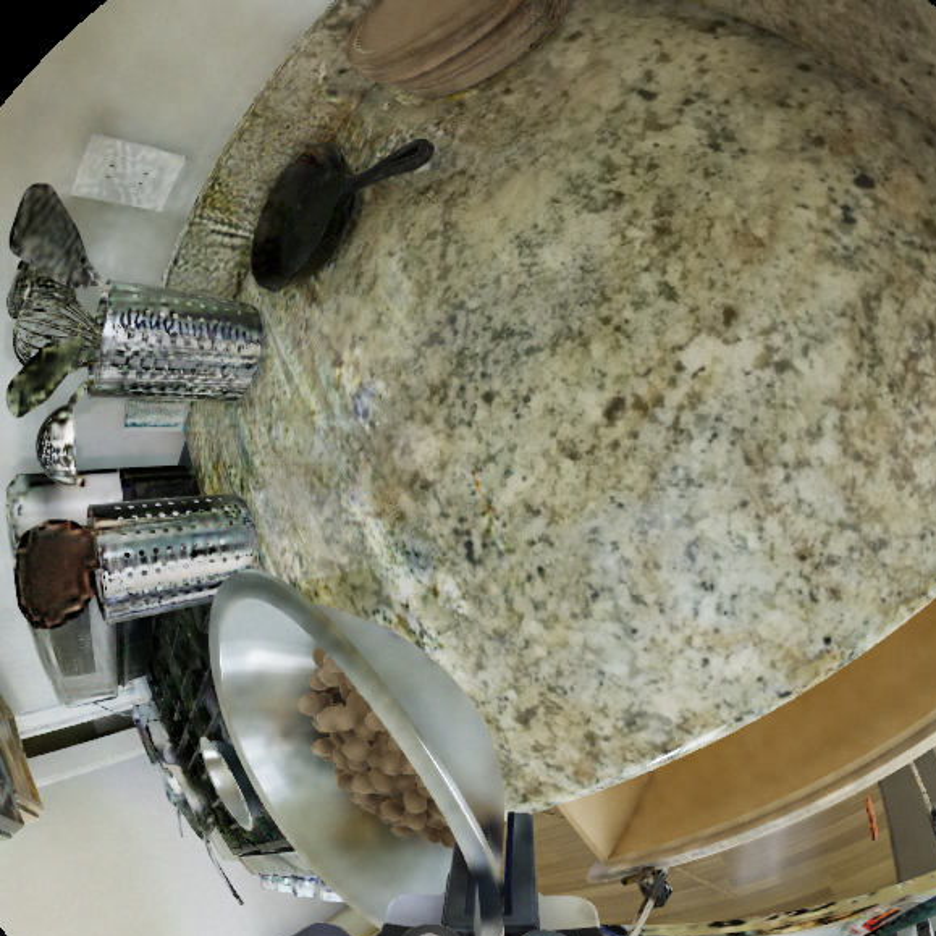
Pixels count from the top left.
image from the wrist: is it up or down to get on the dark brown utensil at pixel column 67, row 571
Up

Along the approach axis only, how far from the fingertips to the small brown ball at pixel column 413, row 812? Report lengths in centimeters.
2.4 cm

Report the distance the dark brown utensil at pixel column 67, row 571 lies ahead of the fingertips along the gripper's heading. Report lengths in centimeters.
15.9 cm

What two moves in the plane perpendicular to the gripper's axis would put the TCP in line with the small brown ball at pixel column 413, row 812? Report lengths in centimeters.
Left by 2.9 cm, down by 1.6 cm

